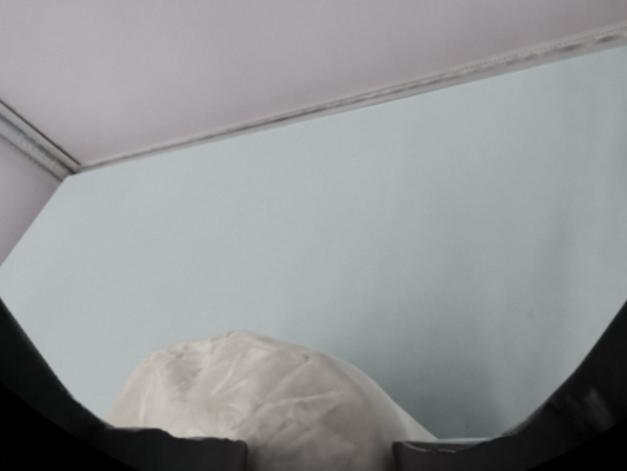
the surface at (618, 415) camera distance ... 3.2 cm
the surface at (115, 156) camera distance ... 63.4 cm
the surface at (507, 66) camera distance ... 33.7 cm
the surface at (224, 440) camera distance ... 8.4 cm
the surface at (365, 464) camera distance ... 9.7 cm
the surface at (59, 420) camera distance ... 3.8 cm
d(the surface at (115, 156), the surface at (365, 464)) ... 62.7 cm
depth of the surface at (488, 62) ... 35.1 cm
